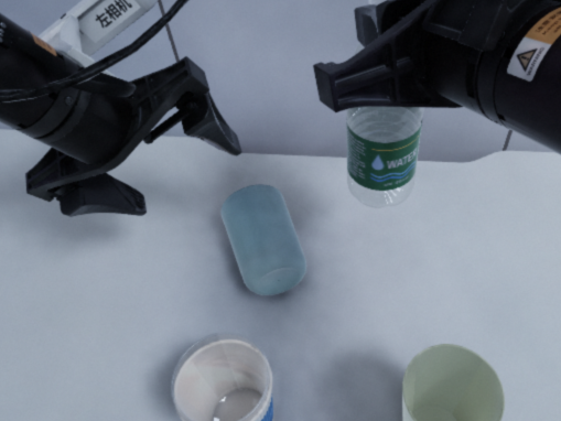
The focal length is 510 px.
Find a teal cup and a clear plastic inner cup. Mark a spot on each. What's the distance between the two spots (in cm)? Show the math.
Teal cup: pixel (267, 238), depth ≈ 50.5 cm
Clear plastic inner cup: pixel (213, 395), depth ≈ 46.0 cm
Gap across the image ≈ 14.7 cm
Depth gap = 50.5 - 46.0 = 4.5 cm
Total distance = √(gap across the image² + depth gap²) = √(14.7² + 4.5²) = 15.4 cm
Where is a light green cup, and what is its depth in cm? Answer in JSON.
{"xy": [455, 388], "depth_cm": 43.2}
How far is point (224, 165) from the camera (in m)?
0.660
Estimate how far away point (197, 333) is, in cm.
52.1
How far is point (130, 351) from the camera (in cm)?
51.2
